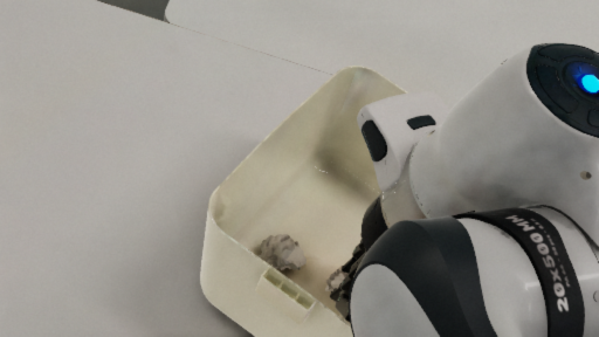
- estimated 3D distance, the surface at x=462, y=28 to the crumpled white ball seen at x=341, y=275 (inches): 18.9
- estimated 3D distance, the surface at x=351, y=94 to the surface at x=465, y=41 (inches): 12.8
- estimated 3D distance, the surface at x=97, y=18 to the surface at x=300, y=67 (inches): 9.3
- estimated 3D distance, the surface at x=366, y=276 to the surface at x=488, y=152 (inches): 4.0
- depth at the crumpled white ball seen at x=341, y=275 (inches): 28.0
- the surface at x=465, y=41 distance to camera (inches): 41.0
